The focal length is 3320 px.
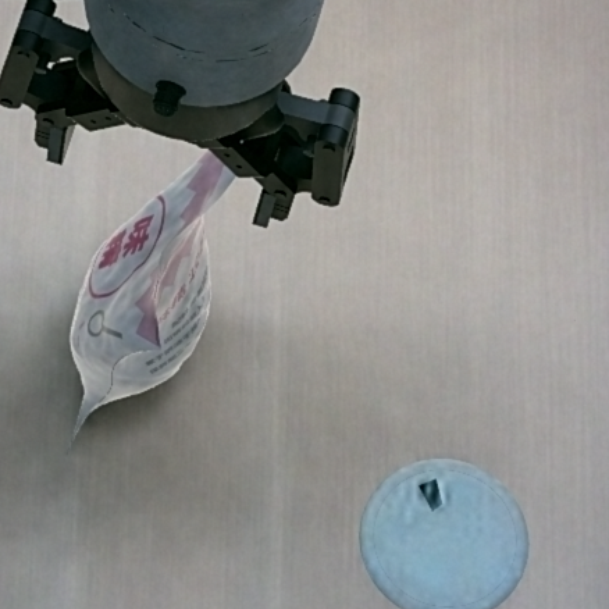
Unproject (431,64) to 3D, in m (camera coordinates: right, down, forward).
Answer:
(0.062, -0.116, 1.610)

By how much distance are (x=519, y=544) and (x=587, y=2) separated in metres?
0.28

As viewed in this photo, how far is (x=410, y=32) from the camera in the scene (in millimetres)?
1616

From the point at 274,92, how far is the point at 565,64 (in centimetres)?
38.0

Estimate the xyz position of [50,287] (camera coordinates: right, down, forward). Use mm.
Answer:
(-118, -8, 1547)

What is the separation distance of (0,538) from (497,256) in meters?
0.27

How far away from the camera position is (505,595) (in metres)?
1.51

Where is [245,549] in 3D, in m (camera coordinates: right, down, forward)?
(-0.027, 0.111, 1.508)

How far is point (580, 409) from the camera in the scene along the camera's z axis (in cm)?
155.0

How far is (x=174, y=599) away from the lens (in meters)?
1.50

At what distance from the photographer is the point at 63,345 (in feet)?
5.04

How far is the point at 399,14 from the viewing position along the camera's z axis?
5.311 ft

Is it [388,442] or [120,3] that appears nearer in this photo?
[120,3]

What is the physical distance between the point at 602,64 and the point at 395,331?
0.18m

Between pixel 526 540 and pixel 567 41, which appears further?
pixel 567 41

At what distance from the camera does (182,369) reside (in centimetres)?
153.8

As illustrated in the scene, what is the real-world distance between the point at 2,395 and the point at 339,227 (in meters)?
0.18

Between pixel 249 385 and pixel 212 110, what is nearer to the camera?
pixel 212 110

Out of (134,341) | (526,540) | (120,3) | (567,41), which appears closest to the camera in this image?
(120,3)

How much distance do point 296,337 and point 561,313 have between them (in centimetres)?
12.6

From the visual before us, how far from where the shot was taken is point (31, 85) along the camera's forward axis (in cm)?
133.6

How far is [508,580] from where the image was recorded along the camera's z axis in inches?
59.52

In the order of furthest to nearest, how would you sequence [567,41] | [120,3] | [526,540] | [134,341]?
[567,41] > [526,540] > [134,341] > [120,3]
